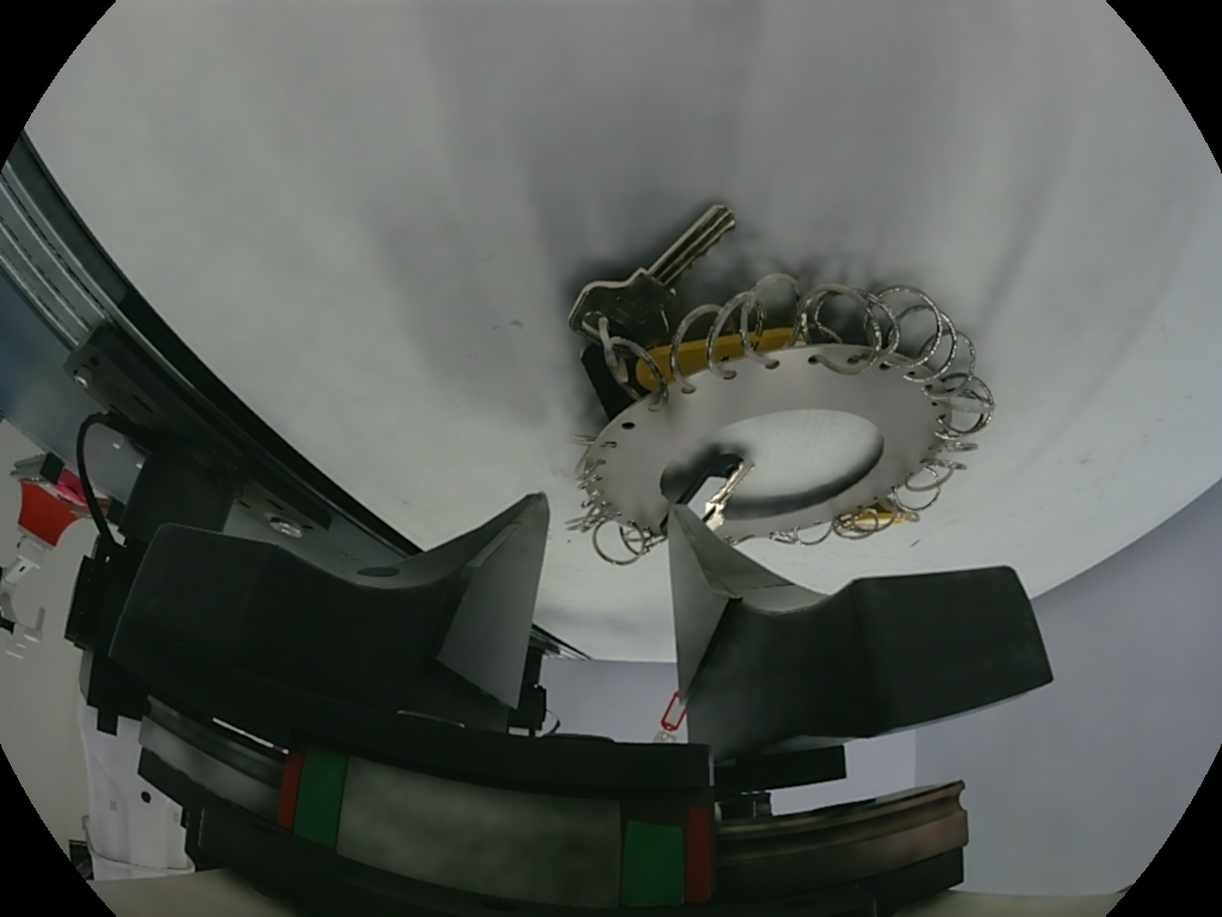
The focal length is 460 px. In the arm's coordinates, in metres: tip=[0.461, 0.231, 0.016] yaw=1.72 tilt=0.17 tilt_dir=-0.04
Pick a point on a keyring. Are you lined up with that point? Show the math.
Keyring: at (648, 447)
Where the gripper would land: (606, 456)
Offset right in the image: about 0.013 m
Offset up in the image: about 0.005 m
Image right, in the arm's axes = (cos(yaw), sin(yaw)) = (cos(1.72), sin(1.72)) = (-0.149, 0.989)
Image up, in the arm's axes = (-sin(yaw), cos(yaw)) = (-0.989, -0.149)
Move = offset right * image right + offset up * image up = 0.013 * (-0.149, 0.989) + 0.005 * (-0.989, -0.149) = (-0.007, 0.012) m
Goal = tip + move = (0.461, 0.231) + (-0.007, 0.012) = (0.454, 0.243) m
Length of the move = sqrt((-0.007)^2 + 0.012^2) = 0.014 m
Lined up (within 0.02 m)? 0.014 < 0.02, so yes
